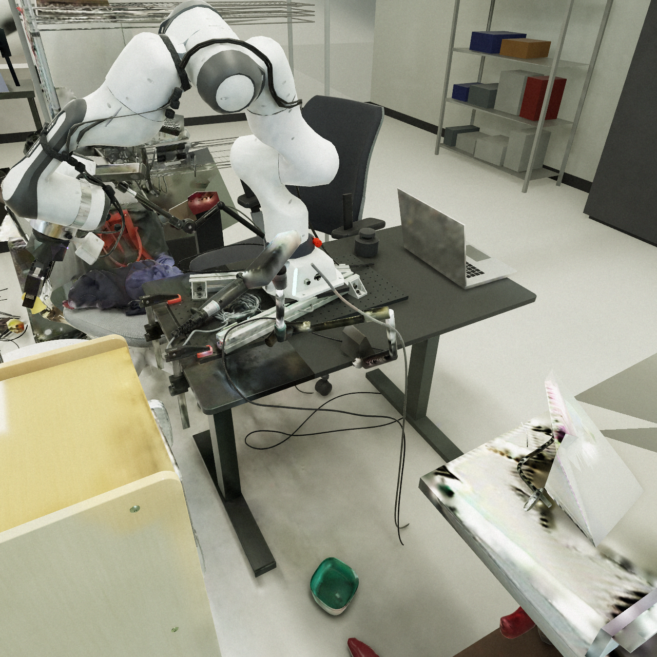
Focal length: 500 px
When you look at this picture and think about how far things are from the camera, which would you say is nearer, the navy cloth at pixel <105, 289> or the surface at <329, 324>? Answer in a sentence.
Out of the navy cloth at pixel <105, 289> and the surface at <329, 324>, closest to the camera is the surface at <329, 324>.
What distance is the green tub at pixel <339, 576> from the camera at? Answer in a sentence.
The green tub at pixel <339, 576> sits 1.48 metres from the camera.
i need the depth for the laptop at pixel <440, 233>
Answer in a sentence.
The camera is separated from the laptop at pixel <440, 233> by 1.45 metres.
